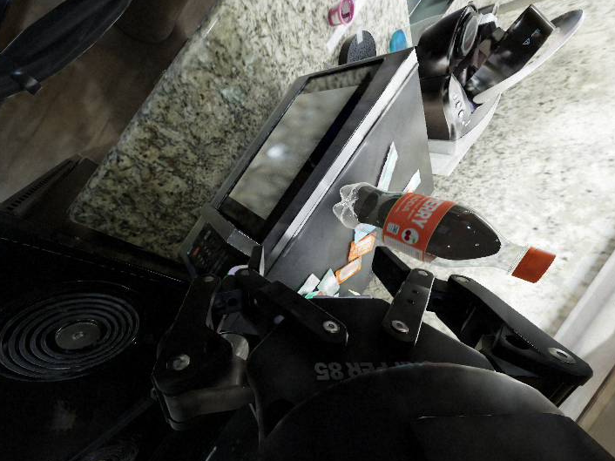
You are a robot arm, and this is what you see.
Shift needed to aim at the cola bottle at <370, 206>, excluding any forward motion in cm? About 8.8 cm to the right and 1.1 cm up.
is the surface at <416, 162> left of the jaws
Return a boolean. false
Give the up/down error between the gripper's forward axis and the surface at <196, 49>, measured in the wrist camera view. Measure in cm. Jog 24.4 cm up.
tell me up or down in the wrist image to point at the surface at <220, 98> Up, in the camera frame.
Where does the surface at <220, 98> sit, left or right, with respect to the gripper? Confirmed: left.
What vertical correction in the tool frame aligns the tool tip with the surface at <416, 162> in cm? Go 5.6 cm up.
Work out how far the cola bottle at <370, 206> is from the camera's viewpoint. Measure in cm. Somewhere near 26.6 cm.
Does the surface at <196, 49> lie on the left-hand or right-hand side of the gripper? The surface at <196, 49>? left.
